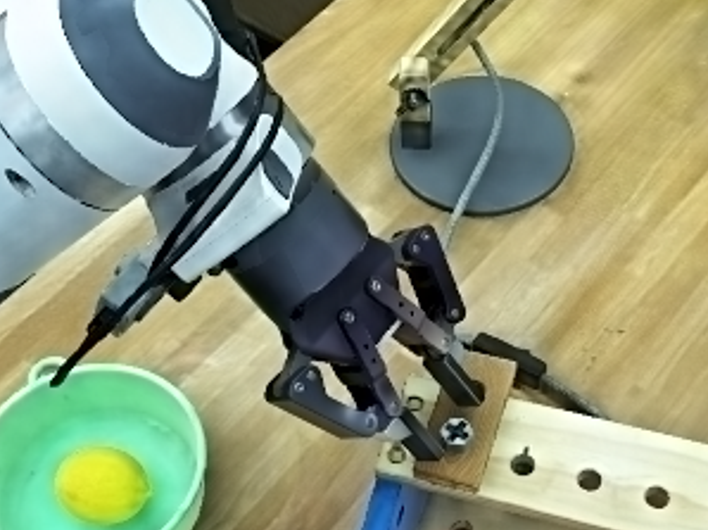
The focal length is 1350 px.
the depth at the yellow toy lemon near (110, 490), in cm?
87.5
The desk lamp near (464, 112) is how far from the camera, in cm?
111.2
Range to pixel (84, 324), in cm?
101.9
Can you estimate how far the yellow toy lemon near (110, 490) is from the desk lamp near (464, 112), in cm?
43.6
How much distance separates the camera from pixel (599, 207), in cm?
105.1
